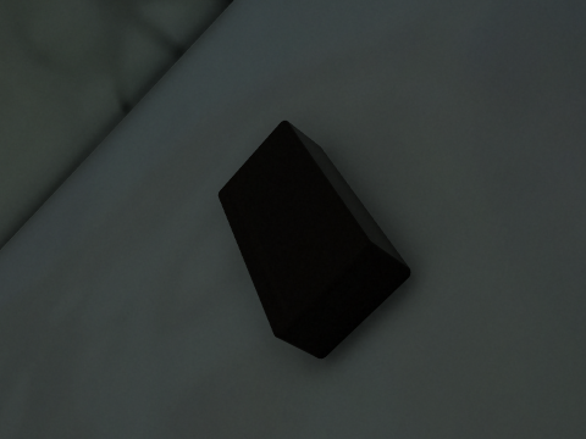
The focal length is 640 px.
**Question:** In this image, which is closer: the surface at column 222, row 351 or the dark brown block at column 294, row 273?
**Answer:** Measured from the camera, the closer of the surface at column 222, row 351 and the dark brown block at column 294, row 273 is the dark brown block at column 294, row 273.

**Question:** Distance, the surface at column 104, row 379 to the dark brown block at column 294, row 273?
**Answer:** The 3D distance between the surface at column 104, row 379 and the dark brown block at column 294, row 273 comes to 9.7 centimeters.

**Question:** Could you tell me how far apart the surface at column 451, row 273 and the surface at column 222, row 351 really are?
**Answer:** The vector from the surface at column 451, row 273 to the surface at column 222, row 351 has a length of 6.7 centimeters.

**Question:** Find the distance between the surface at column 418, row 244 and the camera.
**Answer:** The estimated depth of the surface at column 418, row 244 from the camera is 13.5 centimeters.

